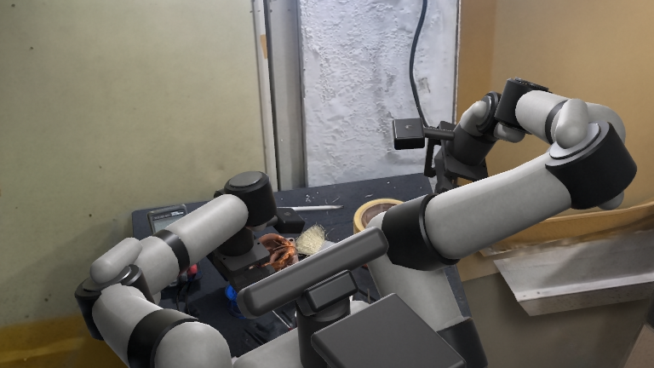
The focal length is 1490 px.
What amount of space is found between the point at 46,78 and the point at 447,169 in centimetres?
65.2

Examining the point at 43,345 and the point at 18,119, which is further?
the point at 43,345

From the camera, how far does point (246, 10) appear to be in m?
2.246

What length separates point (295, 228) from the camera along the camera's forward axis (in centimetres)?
219.7

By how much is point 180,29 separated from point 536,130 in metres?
0.667

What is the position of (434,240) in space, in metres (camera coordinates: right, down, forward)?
(0.123, 0.065, 1.703)

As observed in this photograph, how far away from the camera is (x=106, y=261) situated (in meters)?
1.812

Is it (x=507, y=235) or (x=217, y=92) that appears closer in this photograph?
(x=507, y=235)

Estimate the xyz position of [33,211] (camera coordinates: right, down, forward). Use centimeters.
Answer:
(-47.6, 4.5, 241.2)

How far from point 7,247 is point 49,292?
0.126 metres

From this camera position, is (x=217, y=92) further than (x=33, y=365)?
No

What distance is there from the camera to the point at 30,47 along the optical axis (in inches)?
87.16

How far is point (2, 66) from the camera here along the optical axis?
2.226 m

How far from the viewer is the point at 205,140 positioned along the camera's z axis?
2.388m

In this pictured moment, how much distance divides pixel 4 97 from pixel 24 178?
16.1 cm

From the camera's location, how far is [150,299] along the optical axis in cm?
182.7

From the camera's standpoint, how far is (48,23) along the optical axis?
86.37 inches
